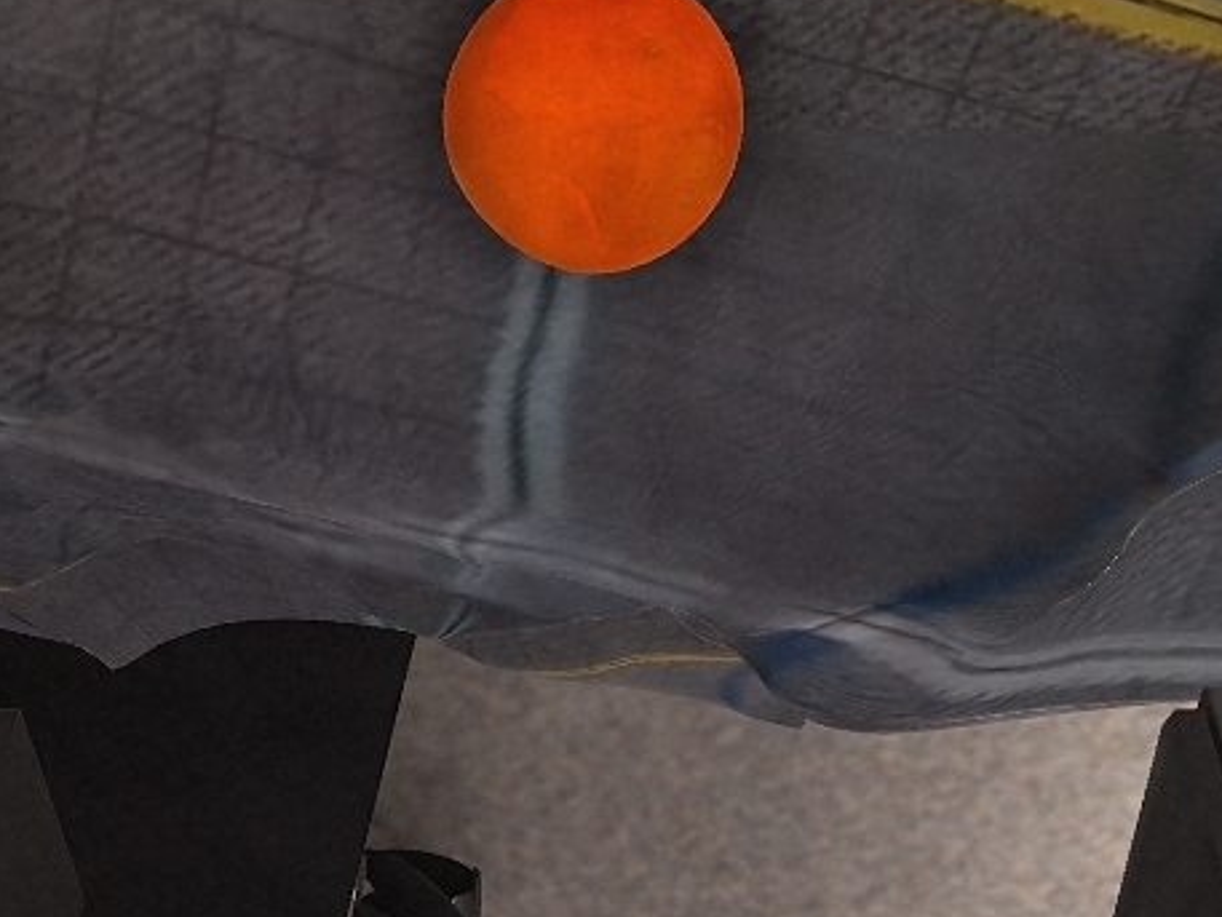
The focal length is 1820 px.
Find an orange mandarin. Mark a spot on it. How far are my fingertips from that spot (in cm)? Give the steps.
Where the fingertips would meet: at (593, 807), depth ≈ 13.6 cm
Orange mandarin: at (541, 143), depth ≈ 23.9 cm
Forward = object depth - fingertip depth = 23.9 - 13.6 = 10.3 cm
Right of the fingertips ≈ -0.9 cm
Down from the fingertips ≈ -7.6 cm
Straight-line distance = √(forward² + right² + down²) = √(10.3² + (-0.9)² + (-7.6)²) = 12.8 cm
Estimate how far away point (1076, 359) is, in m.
0.292
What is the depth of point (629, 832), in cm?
110.5
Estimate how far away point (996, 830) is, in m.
1.115
